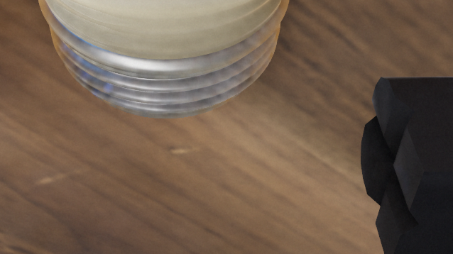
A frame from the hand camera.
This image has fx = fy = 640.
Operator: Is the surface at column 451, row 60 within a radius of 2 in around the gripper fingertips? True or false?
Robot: False.
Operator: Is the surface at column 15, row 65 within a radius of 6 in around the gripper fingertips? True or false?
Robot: True.
